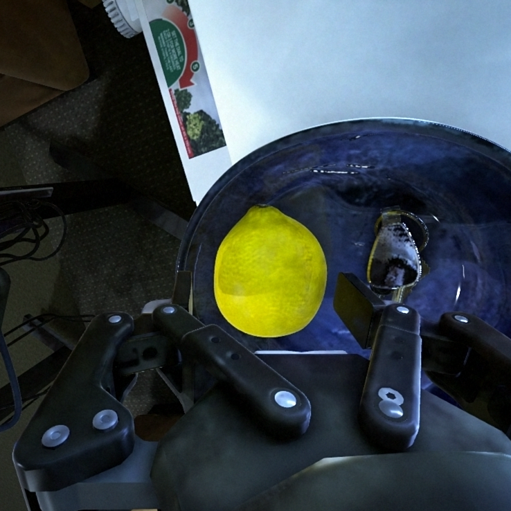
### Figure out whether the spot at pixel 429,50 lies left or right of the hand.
right

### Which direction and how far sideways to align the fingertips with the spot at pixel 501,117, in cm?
12.7cm to the right

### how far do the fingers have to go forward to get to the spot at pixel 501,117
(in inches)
1.0in

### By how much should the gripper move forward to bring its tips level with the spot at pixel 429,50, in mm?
42mm

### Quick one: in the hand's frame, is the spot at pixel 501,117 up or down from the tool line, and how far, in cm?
8.1cm up

